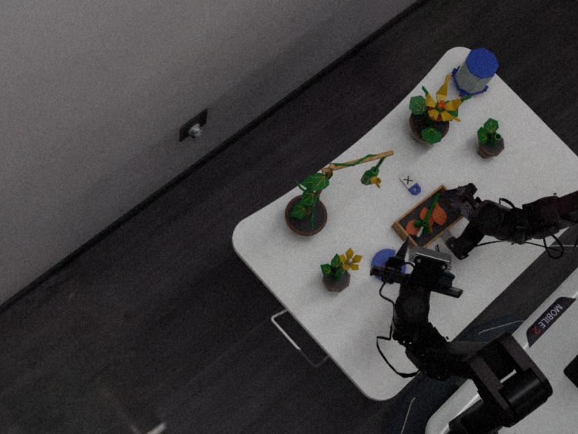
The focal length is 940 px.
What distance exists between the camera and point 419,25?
2903mm

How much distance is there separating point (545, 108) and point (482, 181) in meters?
0.956

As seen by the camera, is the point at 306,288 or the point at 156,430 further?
the point at 156,430

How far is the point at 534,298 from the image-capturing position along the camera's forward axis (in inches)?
105.58

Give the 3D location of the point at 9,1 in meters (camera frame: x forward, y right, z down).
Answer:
(1.299, -0.384, -0.296)

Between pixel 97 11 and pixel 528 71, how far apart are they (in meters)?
1.760

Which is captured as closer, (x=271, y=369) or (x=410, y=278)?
(x=410, y=278)

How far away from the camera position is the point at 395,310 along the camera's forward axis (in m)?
1.613

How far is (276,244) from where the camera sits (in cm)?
191.9

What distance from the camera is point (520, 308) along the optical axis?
2666 millimetres

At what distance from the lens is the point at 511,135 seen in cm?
207.8

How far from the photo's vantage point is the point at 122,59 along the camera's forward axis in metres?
1.713

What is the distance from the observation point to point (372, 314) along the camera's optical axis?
6.244 ft

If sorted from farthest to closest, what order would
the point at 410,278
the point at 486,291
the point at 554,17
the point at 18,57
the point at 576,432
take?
the point at 554,17, the point at 486,291, the point at 576,432, the point at 410,278, the point at 18,57

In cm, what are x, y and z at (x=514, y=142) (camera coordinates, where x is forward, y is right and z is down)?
(207.4, 49.7, -16.5)

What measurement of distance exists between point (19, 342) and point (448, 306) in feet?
3.752

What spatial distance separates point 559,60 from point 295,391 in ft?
4.382
